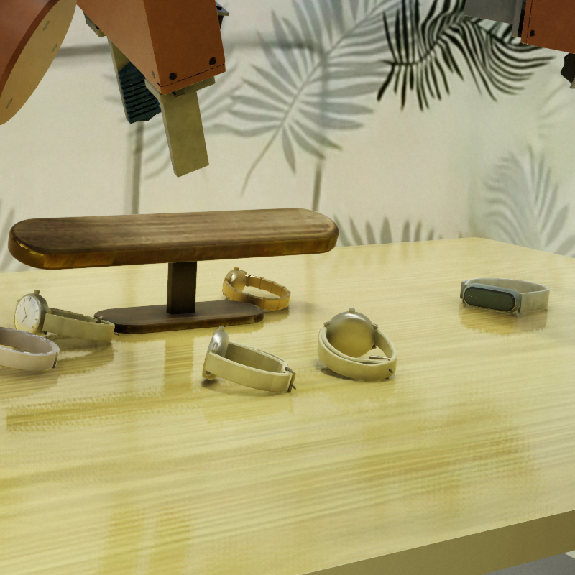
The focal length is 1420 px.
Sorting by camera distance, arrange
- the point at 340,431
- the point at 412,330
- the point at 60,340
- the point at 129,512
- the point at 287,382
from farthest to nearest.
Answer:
the point at 412,330
the point at 60,340
the point at 287,382
the point at 340,431
the point at 129,512

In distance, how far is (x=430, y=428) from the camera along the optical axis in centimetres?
82.0

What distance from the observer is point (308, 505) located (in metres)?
0.688

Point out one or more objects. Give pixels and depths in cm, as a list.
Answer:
- brown wooden stand (100, 241): 98.2 cm
- white band watch (37, 348): 91.7 cm
- beige band watch (346, 341): 95.1 cm
- light grey band watch (494, 291): 112.1 cm
- gold watch (231, 288): 109.6 cm

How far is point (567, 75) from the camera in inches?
42.87

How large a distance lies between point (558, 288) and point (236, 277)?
0.969ft

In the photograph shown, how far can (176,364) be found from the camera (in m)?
0.925

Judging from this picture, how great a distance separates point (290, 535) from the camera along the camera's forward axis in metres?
0.651

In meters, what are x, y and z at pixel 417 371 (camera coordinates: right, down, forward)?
(0.086, 0.055, 0.940)

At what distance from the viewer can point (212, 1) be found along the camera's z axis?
0.836m

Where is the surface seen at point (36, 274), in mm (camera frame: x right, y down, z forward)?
(-206, -10, 1170)

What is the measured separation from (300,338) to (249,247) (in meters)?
0.079

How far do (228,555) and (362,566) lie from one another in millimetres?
59

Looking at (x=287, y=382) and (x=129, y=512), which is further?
(x=287, y=382)

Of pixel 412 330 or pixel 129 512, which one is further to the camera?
pixel 412 330

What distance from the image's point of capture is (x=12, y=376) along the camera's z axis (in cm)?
87.8

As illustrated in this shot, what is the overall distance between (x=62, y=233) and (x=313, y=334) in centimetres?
19.3

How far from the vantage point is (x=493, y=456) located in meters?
0.775
